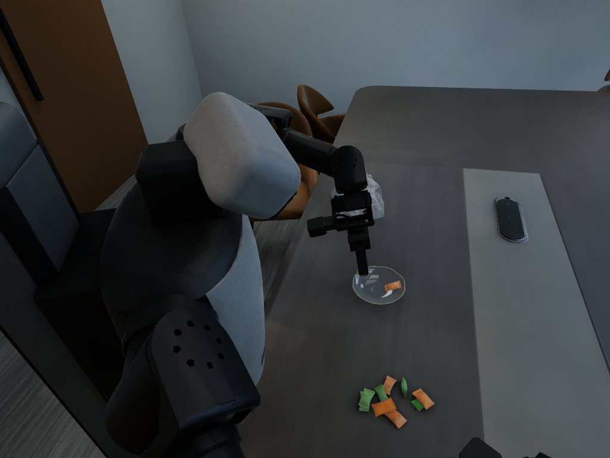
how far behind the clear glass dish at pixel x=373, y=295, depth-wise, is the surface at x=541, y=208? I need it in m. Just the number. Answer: 0.28
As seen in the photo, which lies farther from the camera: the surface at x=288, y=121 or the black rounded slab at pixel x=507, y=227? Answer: black rounded slab at pixel x=507, y=227
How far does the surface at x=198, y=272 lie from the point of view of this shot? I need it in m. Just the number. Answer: 0.46
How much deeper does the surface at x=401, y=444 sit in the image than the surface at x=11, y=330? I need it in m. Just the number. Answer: 0.34
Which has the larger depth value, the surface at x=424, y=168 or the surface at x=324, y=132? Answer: surface at x=324, y=132
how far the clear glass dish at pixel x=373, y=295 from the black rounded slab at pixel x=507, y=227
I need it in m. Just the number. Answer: 0.57
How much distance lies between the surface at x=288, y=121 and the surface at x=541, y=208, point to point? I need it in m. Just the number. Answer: 1.03
